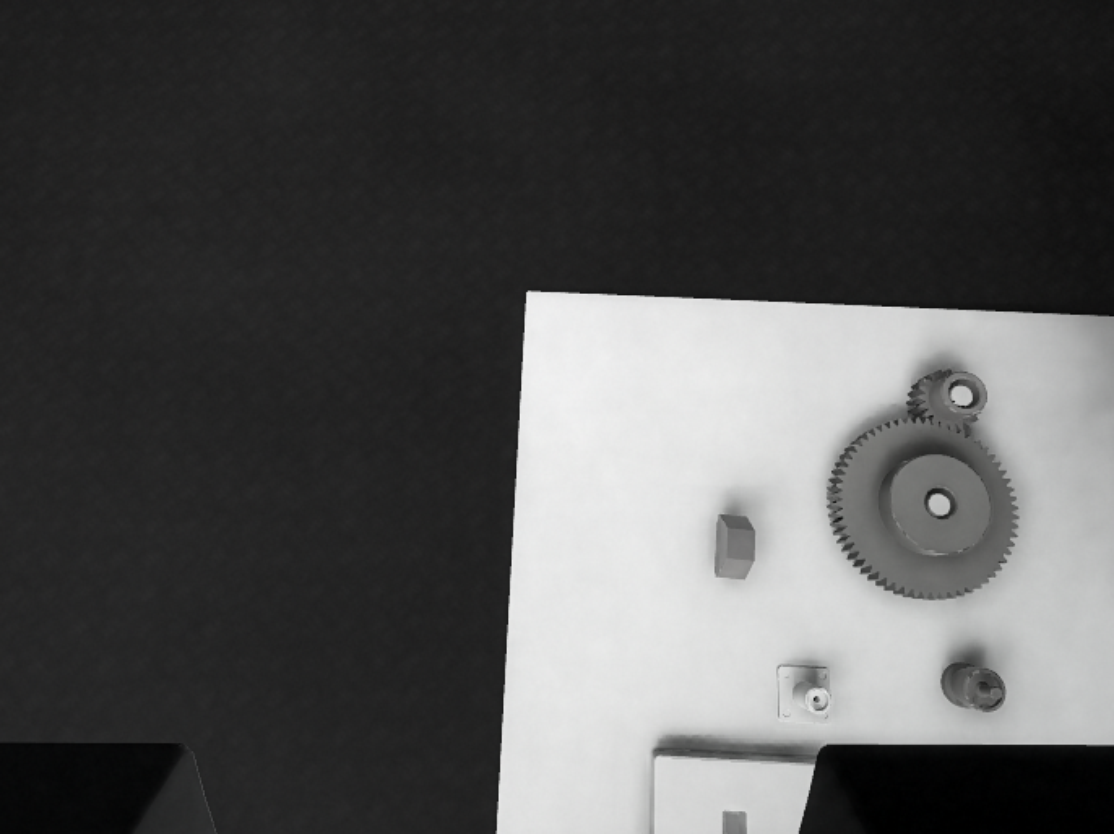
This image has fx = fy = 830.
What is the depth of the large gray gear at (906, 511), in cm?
28.7
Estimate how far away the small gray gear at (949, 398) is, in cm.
29.2
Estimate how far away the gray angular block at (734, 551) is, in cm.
27.2
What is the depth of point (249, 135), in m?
0.35
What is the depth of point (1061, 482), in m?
0.30
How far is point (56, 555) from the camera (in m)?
0.30
